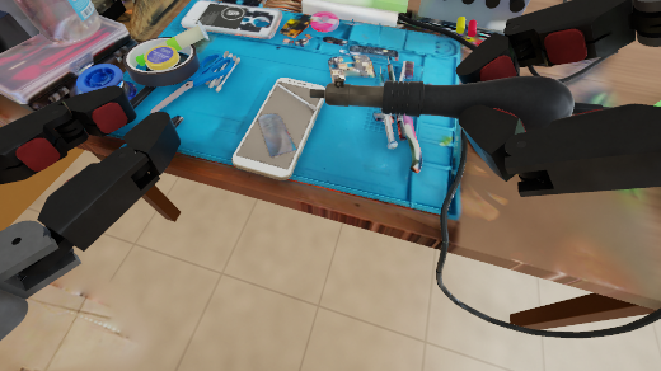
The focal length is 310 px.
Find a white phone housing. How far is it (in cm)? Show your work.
Location: (243, 26)
Opposite edges: (187, 12), (279, 25)
Apparent size = √((279 - 187)² + (25 - 12)²) = 93 px
True size ≈ 15.6 cm
Distance from the camera = focal length · true size / apparent size = 310 · 15.6 / 93 = 52.0 cm
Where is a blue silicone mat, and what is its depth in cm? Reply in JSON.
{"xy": [221, 118], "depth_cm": 39.5}
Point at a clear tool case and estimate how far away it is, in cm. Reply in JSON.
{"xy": [40, 55], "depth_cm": 39.1}
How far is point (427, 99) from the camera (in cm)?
28.2
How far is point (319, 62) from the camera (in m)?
0.457
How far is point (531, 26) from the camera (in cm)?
27.6
